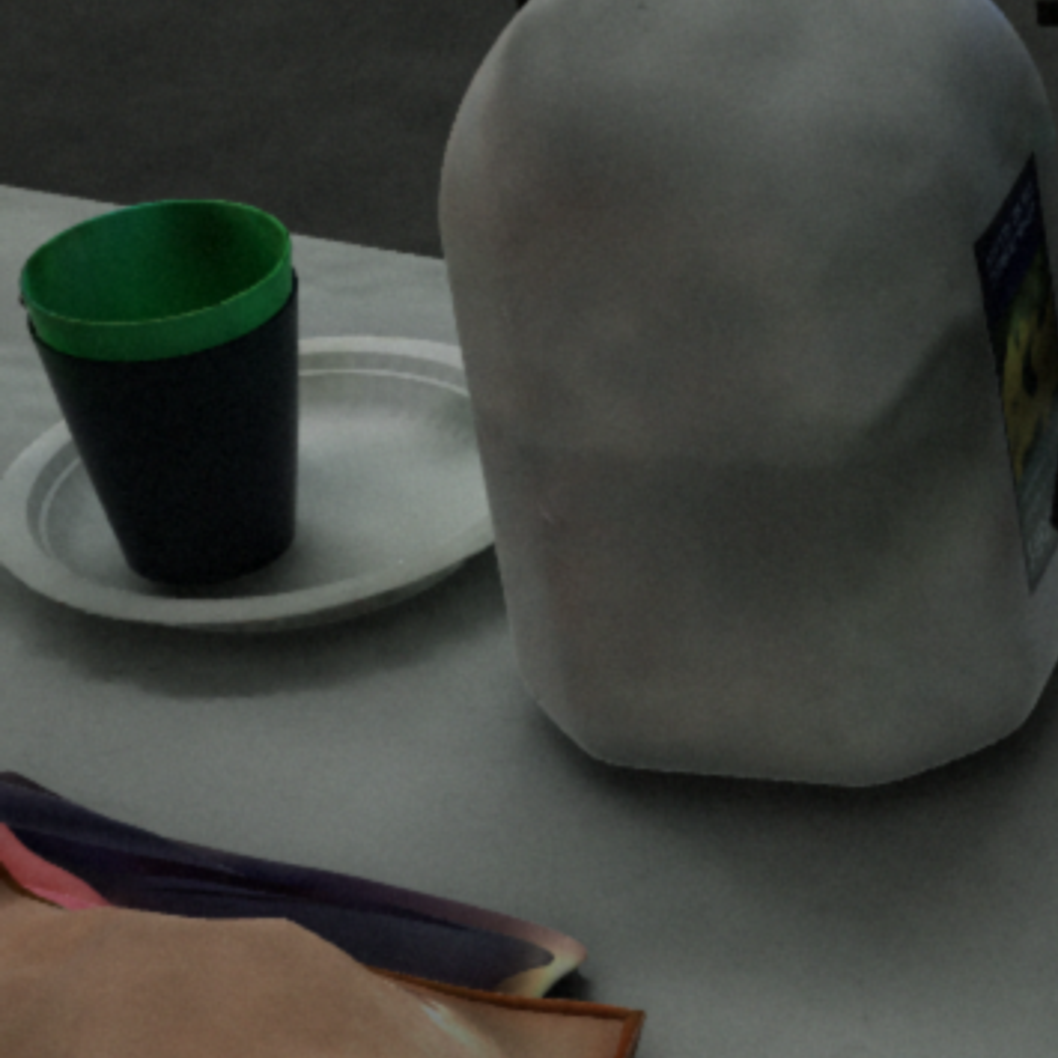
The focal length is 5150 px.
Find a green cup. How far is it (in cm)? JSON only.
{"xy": [207, 287], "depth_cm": 153.6}
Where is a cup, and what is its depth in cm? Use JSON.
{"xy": [195, 460], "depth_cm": 149.1}
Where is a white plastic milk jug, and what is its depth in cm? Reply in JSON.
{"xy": [832, 579], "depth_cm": 135.9}
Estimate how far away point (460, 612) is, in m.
1.50
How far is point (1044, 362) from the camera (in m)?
1.40
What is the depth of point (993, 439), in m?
1.36
